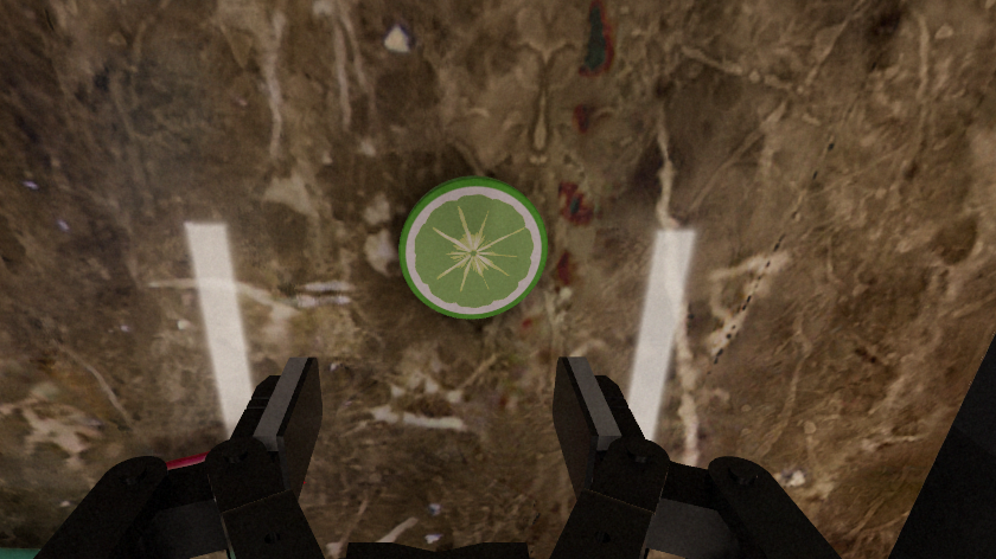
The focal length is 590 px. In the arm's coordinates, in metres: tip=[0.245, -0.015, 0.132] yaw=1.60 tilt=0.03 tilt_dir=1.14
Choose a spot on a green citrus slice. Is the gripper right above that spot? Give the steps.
Green citrus slice: at (460, 255)
Spot straight below the gripper: (434, 309)
Gap right in the image ≈ 0.009 m
Gap up in the image ≈ 0.021 m
Image right, in the arm's axes = (cos(yaw), sin(yaw)) = (cos(1.60), sin(1.60)) = (-0.029, 1.000)
Image up, in the arm's axes = (-sin(yaw), cos(yaw)) = (-1.000, -0.029)
Move = gap right * image right + gap up * image up = 0.009 * (-0.029, 1.000) + 0.021 * (-1.000, -0.029) = (-0.021, 0.008) m
Target = tip + move = (0.245, -0.015) + (-0.021, 0.008) = (0.224, -0.007) m
Length of the move = sqrt((-0.021)^2 + 0.008^2) = 0.022 m
Lined up (within 0.02 m)? 0.022 >= 0.02, so no
